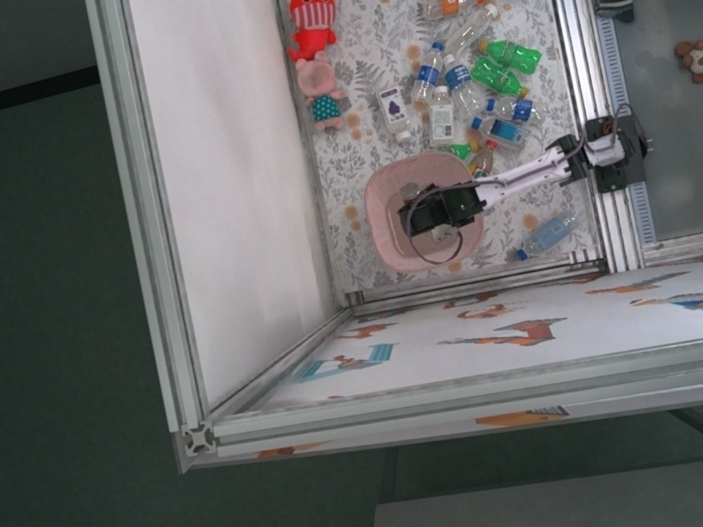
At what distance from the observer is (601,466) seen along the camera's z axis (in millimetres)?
2058

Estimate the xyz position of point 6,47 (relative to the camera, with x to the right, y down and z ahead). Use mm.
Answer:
(-1418, -888, 1972)

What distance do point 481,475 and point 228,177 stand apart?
1918 millimetres

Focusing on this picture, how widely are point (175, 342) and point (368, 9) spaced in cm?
123.3

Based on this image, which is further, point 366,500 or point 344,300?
point 366,500

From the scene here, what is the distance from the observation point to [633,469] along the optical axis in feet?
4.438

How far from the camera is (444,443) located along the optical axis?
2.142 m

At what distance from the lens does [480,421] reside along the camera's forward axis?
0.434m

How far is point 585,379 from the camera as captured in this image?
40.3cm

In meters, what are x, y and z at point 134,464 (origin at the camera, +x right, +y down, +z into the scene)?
(-1.057, 0.977, 2.333)

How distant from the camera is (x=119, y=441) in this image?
2341 millimetres

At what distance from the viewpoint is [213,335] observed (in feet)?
1.870

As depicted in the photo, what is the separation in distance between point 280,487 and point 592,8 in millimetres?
2206

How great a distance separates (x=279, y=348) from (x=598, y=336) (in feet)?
1.603

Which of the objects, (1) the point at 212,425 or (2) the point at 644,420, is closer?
(1) the point at 212,425

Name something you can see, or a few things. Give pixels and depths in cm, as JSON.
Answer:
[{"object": "clear plastic bottle", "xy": [557, 233], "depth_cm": 125.3}, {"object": "pink pig plush", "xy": [319, 79], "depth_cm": 130.5}, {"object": "green plastic bottle", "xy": [498, 73], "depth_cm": 126.1}]

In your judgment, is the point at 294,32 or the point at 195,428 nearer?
the point at 195,428

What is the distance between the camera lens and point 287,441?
43.6cm
